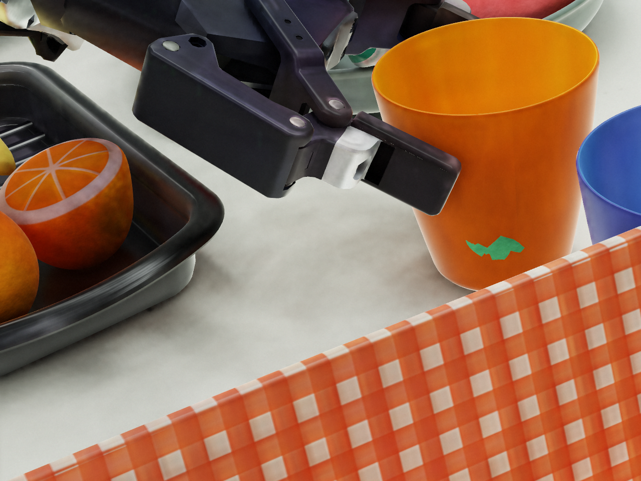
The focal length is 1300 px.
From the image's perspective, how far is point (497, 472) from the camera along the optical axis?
31.1cm

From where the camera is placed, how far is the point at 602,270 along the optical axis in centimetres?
31.0

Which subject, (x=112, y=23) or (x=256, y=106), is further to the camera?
(x=112, y=23)

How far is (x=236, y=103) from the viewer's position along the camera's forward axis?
0.400 m

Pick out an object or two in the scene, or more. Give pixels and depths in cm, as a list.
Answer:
- halved toy orange (59, 217): 49.3 cm

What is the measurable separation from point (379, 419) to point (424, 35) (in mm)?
218

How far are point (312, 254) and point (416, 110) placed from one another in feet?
0.347

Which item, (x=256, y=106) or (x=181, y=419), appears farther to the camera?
(x=256, y=106)

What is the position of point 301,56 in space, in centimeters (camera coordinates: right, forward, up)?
(-0.6, 42.3, 6.0)

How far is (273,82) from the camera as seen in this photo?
1.463ft

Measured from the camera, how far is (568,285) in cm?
30.7

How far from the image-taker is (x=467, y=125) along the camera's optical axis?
419 millimetres

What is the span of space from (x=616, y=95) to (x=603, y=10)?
0.314 ft

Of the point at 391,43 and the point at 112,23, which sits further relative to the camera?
the point at 391,43

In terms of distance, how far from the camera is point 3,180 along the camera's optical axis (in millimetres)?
604

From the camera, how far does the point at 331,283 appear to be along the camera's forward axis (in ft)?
1.621

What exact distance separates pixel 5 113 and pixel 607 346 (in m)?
0.420

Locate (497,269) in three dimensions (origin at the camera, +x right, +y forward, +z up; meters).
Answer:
(0.062, 0.460, -0.010)
